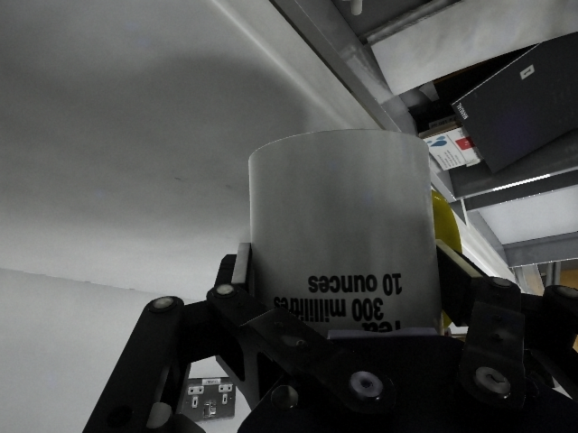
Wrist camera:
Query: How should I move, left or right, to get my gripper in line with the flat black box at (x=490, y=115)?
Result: right
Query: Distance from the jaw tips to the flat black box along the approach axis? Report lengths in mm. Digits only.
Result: 295
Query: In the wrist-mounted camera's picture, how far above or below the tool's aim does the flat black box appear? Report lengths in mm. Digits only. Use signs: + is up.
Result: +42
